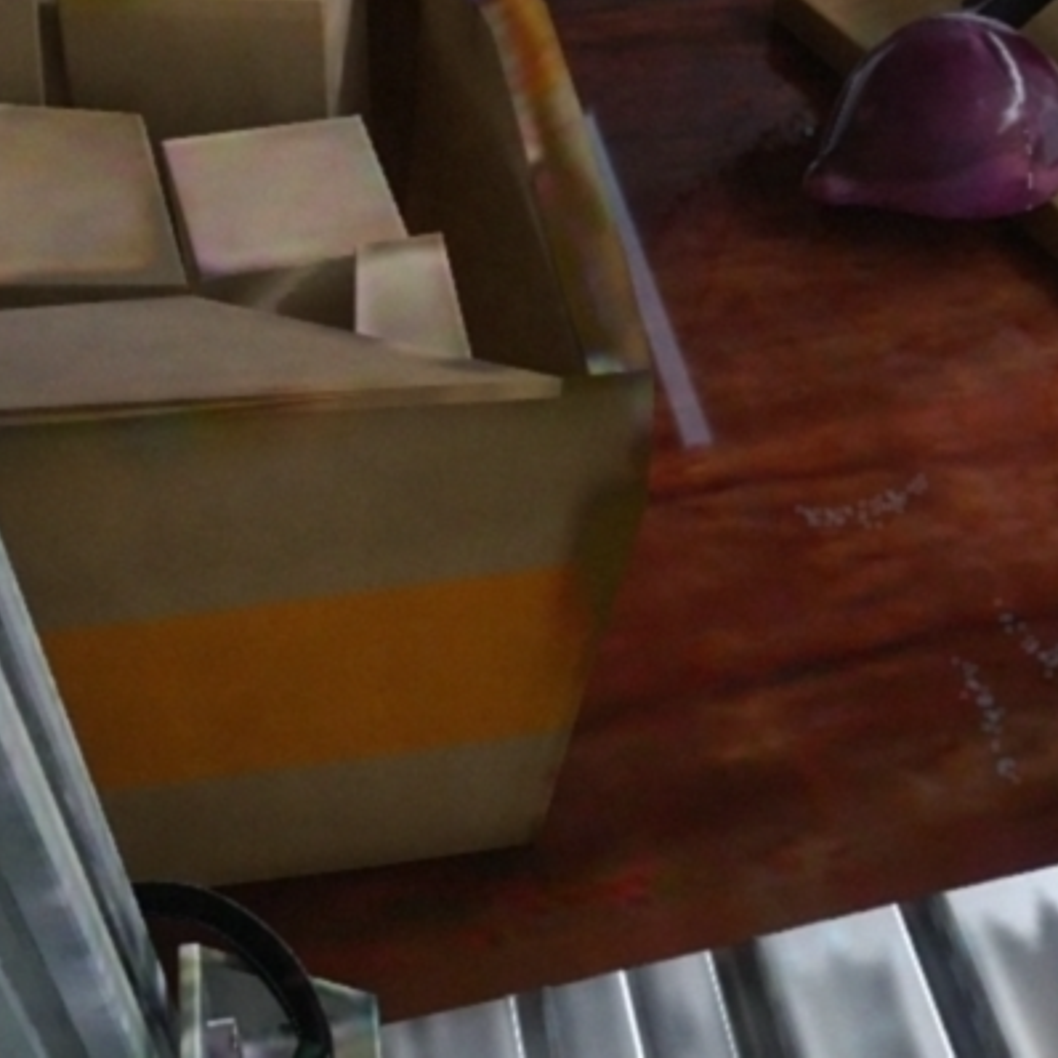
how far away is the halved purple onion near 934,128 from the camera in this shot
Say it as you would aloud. Forty-six centimetres.
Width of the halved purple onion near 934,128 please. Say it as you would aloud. Six centimetres.
